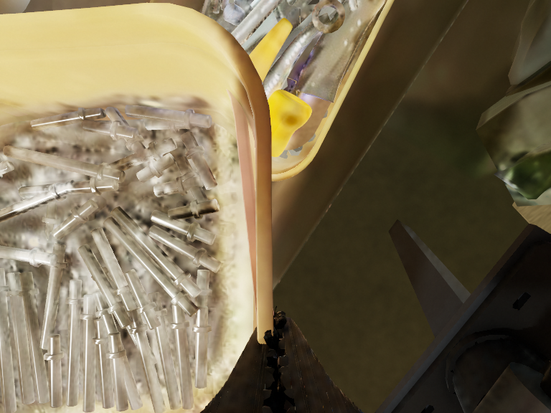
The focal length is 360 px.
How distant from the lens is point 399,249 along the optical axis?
72.5cm

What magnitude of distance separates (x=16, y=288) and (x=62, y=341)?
0.097 feet

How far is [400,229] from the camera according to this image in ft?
2.814

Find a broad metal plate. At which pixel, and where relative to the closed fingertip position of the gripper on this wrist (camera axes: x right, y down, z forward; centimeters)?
(321, 80), offset (3.1, -12.2, 15.2)

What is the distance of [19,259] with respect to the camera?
143 mm

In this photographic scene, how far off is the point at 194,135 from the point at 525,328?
26.3 cm

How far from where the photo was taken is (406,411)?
0.909ft

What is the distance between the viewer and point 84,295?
14.8cm

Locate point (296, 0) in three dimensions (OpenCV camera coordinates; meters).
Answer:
(0.015, -0.148, 0.256)

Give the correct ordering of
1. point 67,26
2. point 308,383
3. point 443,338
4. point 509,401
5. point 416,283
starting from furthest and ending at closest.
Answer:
point 416,283 → point 443,338 → point 509,401 → point 67,26 → point 308,383

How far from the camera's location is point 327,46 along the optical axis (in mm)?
246

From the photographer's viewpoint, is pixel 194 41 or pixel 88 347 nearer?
pixel 194 41

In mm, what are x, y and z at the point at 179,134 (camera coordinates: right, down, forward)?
(-38, -28, 140)

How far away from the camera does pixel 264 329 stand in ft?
0.254

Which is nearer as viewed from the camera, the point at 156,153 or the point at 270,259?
the point at 270,259

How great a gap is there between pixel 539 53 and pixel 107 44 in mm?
809

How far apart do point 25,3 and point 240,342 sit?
394mm

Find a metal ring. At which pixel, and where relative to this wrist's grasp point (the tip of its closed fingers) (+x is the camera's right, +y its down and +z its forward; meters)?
(338, 8), offset (0.041, -0.166, 0.139)

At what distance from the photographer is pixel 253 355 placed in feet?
0.234
